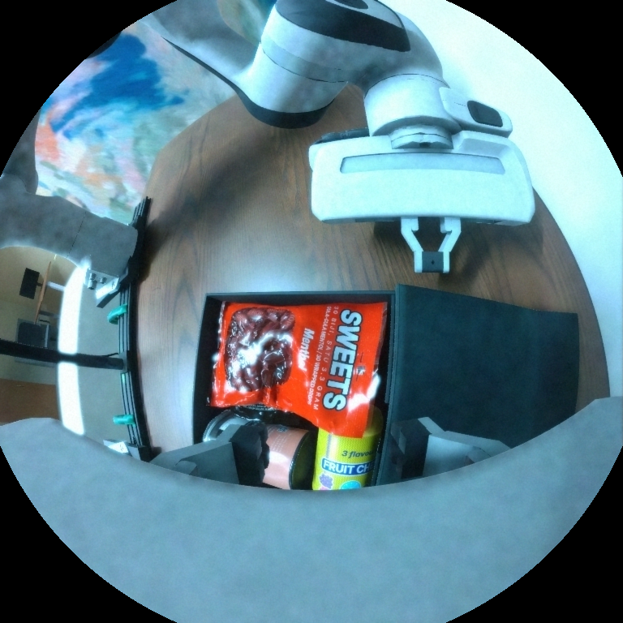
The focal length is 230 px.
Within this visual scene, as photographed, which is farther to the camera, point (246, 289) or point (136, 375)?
point (136, 375)

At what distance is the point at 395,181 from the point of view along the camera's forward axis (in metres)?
0.157

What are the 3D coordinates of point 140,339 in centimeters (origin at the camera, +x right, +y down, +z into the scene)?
(-34.0, 5.6, 37.7)

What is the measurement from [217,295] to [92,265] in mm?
379

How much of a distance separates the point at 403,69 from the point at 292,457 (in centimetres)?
33.5

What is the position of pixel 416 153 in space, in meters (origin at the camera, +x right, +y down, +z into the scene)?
(0.085, -0.128, 0.146)

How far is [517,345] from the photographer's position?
156 mm

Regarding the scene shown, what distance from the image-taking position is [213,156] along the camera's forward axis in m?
0.427

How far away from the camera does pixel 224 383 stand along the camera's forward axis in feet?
0.652

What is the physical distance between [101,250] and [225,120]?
475mm

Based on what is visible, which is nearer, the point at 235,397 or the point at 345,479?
the point at 345,479

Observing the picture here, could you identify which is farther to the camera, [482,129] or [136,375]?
[136,375]

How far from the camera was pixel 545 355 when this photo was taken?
15.4 cm

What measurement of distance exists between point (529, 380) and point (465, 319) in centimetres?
11.2

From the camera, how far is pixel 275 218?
31.3cm

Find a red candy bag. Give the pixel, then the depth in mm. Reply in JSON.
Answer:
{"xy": [302, 344], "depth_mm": 175}

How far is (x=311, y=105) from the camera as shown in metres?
0.166

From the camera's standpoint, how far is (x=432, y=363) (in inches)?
5.80
